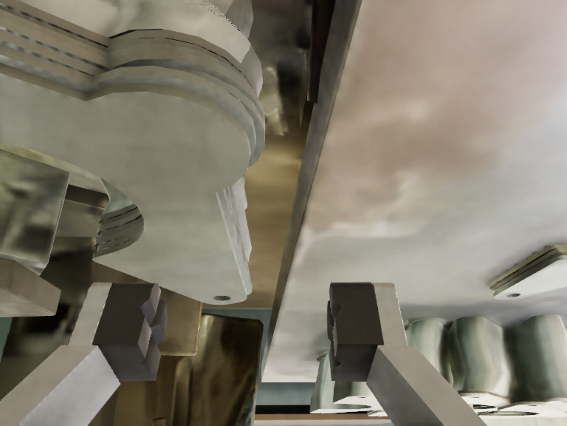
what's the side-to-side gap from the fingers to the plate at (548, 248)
Right: 14.2 centimetres.
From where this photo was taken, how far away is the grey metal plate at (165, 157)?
9.4 centimetres.
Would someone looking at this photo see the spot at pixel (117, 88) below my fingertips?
No.
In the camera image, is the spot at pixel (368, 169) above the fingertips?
Yes.
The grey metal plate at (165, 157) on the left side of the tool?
Yes.
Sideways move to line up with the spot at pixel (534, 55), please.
Right: 7.3 centimetres.
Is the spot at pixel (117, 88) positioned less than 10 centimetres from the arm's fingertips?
Yes.
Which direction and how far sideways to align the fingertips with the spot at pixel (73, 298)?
Left: 13.7 centimetres.
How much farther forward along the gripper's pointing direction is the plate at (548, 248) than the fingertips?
7.9 centimetres.
